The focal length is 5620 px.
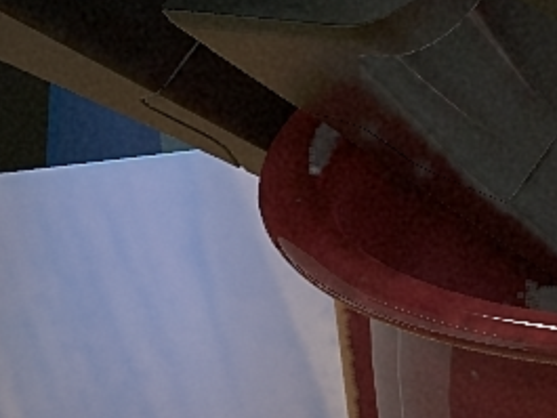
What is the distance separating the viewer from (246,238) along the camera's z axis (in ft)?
3.83

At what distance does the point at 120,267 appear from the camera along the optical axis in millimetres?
1156

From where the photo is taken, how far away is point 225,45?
0.46 m

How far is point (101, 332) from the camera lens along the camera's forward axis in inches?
44.19

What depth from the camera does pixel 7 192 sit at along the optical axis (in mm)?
1204

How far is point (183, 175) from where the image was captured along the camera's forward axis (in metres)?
1.21

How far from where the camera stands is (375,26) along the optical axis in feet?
1.46

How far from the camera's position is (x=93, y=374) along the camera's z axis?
1.10 meters

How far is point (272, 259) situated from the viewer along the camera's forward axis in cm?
115.3
